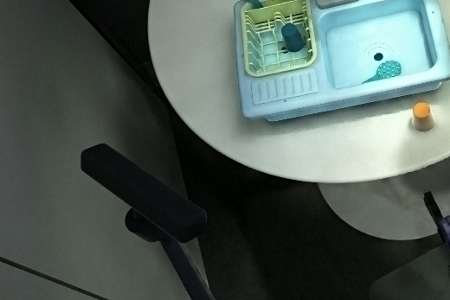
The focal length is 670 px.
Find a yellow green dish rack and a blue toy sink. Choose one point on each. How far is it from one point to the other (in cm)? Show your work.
Yellow green dish rack: at (273, 10), depth ≈ 134.9 cm
Blue toy sink: at (400, 25), depth ≈ 131.2 cm
Difference across the image ≈ 24.8 cm
Depth difference = 134.9 - 131.2 = 3.7 cm
Distance = √(difference across the image² + depth difference²) = √(24.8² + 3.7²) = 25.1 cm
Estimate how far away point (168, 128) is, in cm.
261.2
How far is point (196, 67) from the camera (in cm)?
144.5
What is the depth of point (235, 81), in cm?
140.2
